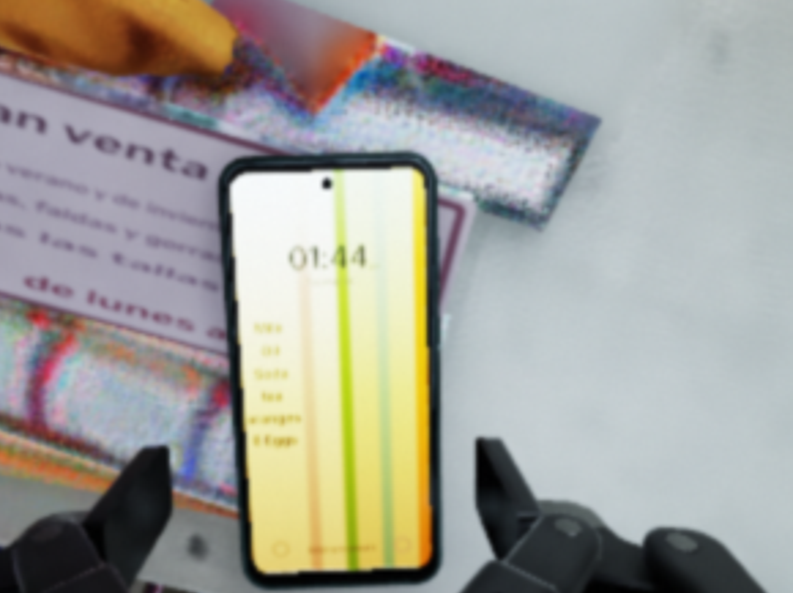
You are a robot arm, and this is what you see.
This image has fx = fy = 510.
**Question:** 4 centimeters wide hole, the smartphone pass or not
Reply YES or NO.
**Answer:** NO

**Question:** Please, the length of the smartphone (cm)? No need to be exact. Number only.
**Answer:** 17

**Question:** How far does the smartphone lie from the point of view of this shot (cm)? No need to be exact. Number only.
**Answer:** 20

